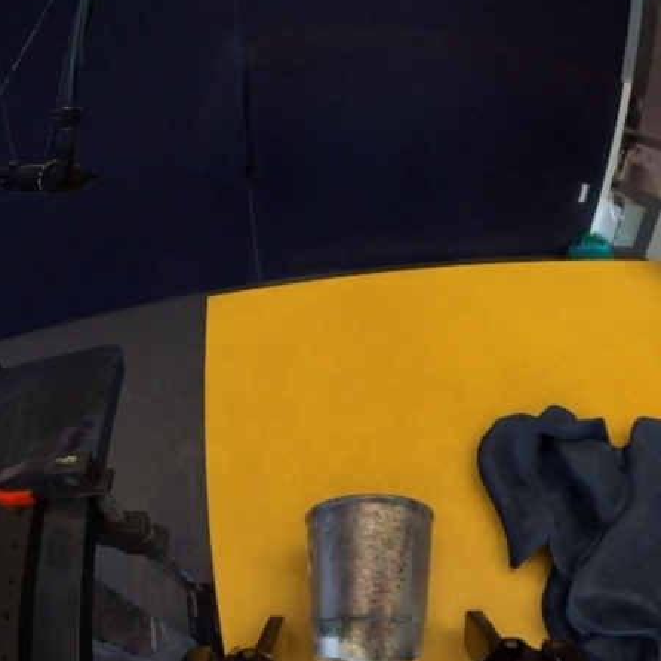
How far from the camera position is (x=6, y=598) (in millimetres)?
151

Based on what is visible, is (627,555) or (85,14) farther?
(85,14)

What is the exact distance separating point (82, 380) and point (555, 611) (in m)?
0.406

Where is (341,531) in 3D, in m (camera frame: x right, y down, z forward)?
(0.004, 0.084, 0.153)

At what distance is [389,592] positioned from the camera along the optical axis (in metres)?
0.133

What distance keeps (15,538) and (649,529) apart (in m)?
0.411

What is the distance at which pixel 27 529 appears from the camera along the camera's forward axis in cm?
19.2

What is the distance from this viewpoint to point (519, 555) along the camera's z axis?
0.587 feet

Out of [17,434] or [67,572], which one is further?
[17,434]

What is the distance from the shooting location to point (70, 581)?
178 mm

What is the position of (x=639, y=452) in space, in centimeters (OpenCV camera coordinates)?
(21.8, 8.0, 21.5)

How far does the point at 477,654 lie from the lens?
0.123 metres

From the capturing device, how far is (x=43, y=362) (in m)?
0.350

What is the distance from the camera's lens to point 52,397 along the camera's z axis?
308 mm

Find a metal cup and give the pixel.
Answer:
[383, 596]

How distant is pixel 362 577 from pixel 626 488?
0.640 ft

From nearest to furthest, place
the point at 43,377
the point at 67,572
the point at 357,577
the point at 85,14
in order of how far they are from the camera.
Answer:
1. the point at 357,577
2. the point at 67,572
3. the point at 85,14
4. the point at 43,377

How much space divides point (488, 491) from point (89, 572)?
26.6 centimetres
